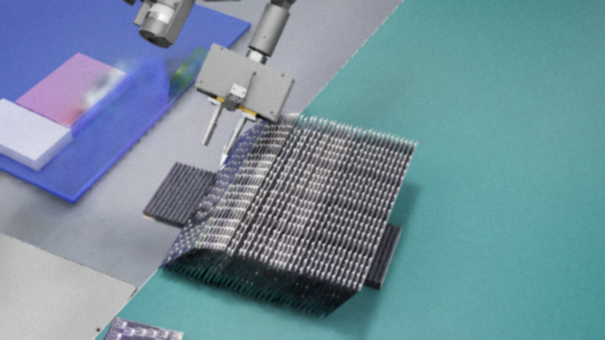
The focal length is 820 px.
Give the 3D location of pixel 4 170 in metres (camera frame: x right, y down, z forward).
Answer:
(-0.967, 0.002, 2.657)

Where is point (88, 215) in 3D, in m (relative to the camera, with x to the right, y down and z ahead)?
(-0.672, 0.144, 2.573)

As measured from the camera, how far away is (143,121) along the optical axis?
2.830 metres

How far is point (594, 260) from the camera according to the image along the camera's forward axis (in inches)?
60.35

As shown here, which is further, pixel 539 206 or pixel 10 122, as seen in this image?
pixel 10 122

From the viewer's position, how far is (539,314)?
1442mm

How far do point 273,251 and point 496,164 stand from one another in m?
0.576

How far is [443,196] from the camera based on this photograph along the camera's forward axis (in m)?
1.633

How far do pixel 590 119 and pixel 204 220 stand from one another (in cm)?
91.0

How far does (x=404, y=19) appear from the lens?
6.742 feet

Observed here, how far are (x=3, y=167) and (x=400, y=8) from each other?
1405mm

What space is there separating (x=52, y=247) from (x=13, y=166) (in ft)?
1.161

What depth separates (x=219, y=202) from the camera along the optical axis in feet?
4.769

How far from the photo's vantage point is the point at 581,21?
6.806 feet

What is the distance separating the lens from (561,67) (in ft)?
6.361

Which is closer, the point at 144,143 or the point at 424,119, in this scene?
the point at 424,119

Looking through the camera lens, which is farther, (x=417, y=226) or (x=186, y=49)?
(x=186, y=49)
